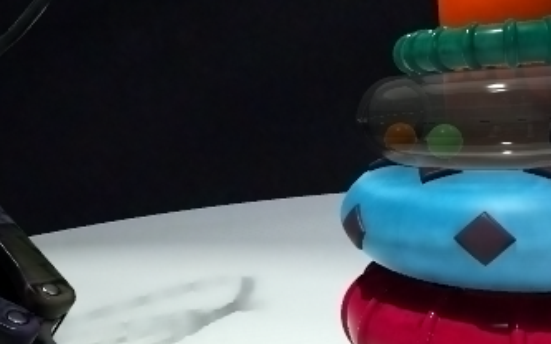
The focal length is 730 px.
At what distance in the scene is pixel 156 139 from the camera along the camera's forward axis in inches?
50.78

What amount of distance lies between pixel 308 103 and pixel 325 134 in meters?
0.073

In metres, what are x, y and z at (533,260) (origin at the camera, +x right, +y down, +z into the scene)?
(0.052, 0.018, 0.145)

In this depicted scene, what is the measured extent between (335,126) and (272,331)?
1.140 metres

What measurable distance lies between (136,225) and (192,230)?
0.245 feet

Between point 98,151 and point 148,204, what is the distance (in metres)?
0.126

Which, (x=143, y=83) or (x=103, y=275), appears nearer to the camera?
(x=103, y=275)

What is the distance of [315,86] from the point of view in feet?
4.710

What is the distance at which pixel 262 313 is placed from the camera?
372mm

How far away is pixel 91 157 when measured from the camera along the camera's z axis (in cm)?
124.0

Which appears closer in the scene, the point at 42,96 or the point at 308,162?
the point at 42,96

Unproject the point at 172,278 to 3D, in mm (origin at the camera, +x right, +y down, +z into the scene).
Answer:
(-63, 66, 461)

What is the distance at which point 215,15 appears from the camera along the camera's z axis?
52.30 inches

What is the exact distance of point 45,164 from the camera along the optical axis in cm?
120.6

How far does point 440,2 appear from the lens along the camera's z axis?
18.4 centimetres

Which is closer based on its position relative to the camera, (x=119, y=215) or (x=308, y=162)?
(x=119, y=215)

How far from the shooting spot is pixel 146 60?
1.273 metres
